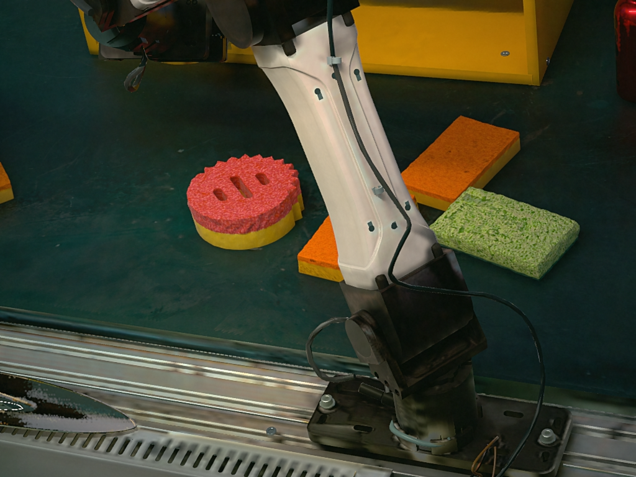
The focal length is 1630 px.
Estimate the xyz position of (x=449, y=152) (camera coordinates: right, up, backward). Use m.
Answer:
(0.124, 0.081, -1.537)

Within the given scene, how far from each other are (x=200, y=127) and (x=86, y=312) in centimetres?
28.8

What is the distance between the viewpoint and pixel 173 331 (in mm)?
1421

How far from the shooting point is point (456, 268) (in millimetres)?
1201

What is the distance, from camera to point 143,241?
1527 mm

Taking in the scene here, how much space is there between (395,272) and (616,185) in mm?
389

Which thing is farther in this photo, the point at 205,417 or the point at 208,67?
the point at 208,67

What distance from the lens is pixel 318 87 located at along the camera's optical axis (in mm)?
1142

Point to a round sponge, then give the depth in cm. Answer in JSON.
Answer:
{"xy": [254, 204], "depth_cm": 148.8}

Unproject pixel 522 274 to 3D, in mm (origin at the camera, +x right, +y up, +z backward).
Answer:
(177, -32, -1414)

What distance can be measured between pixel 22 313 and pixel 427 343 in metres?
0.445

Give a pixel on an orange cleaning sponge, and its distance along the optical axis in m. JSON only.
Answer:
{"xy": [458, 168], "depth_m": 1.516}

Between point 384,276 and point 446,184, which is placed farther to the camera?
point 446,184

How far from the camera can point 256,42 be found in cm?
113.2

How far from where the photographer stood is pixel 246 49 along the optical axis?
5.719 ft

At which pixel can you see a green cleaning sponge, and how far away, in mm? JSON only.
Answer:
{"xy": [504, 218], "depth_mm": 1449}

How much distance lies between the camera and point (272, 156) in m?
1.606

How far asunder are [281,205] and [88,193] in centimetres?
22.4

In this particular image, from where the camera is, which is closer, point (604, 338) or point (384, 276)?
point (384, 276)

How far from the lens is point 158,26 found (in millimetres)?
1435
